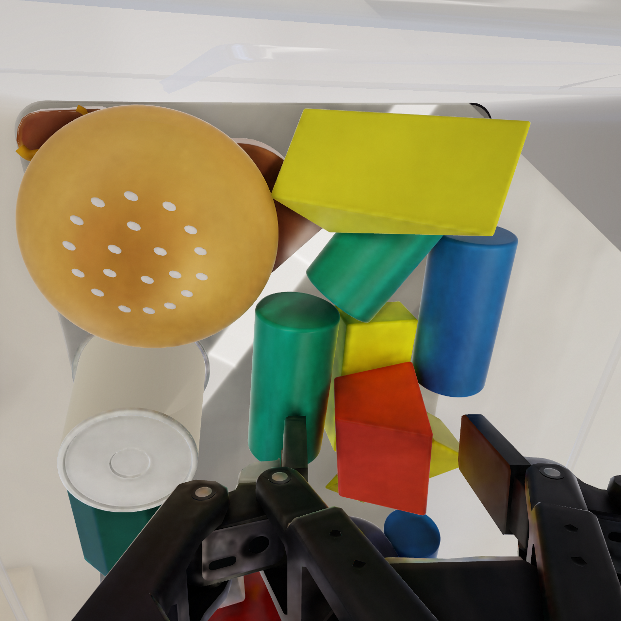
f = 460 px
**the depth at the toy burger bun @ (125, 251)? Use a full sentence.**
In this image, the depth of the toy burger bun @ (125, 251) is roughly 121 mm.

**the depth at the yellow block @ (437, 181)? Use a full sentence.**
In this image, the depth of the yellow block @ (437, 181) is roughly 115 mm.

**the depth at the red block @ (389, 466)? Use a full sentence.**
In this image, the depth of the red block @ (389, 466) is roughly 159 mm.

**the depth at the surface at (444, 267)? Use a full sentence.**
In this image, the depth of the surface at (444, 267) is roughly 160 mm.

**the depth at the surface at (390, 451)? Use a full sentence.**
In this image, the depth of the surface at (390, 451) is roughly 155 mm.

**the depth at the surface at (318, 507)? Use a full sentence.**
In this image, the depth of the surface at (318, 507) is roughly 104 mm.

